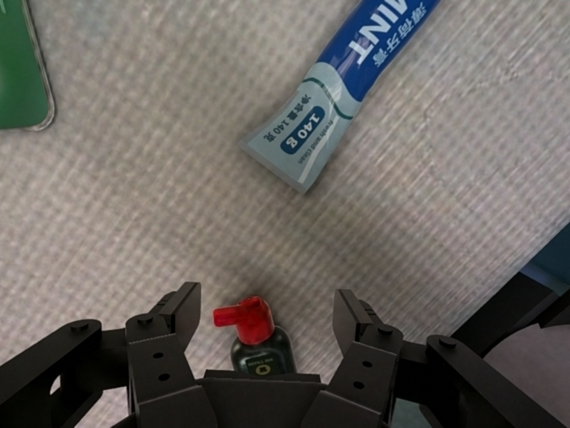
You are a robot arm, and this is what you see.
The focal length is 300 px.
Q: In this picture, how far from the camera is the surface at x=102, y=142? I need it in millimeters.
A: 197 mm.
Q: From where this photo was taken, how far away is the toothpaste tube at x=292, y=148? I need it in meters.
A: 0.189 m.
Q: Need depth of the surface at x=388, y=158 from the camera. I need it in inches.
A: 8.6 in.
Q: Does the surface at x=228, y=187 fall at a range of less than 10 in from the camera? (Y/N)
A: Y.
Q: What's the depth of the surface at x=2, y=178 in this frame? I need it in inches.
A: 7.8 in.
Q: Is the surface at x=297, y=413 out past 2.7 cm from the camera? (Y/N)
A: Y.
